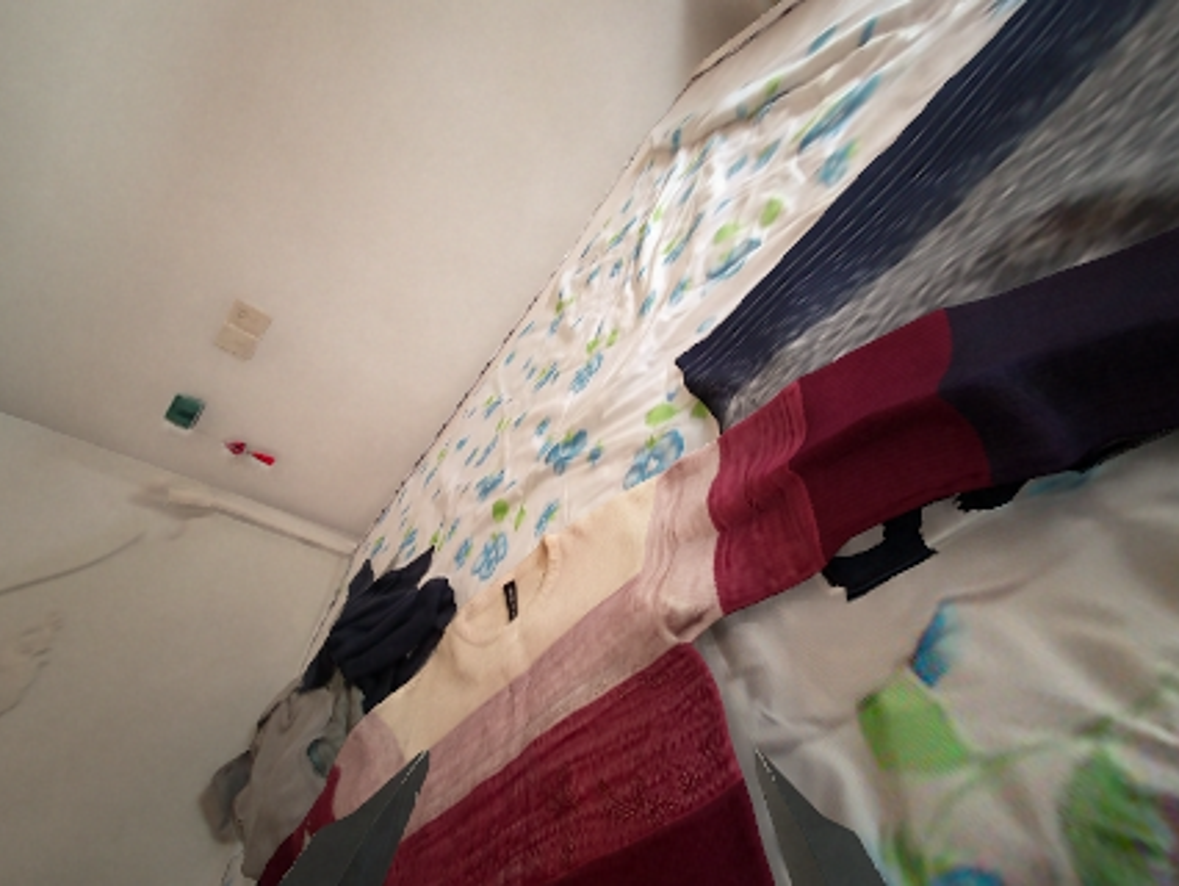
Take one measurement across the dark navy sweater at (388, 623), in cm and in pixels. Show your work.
True size ≈ 32.1 cm
Endpoints: (357, 687), (426, 548)
Size in pixels = √((426 − 357)² + (687 − 548)²) = 155 px
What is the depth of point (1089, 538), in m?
0.186
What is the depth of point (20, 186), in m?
1.070
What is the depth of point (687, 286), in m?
0.639
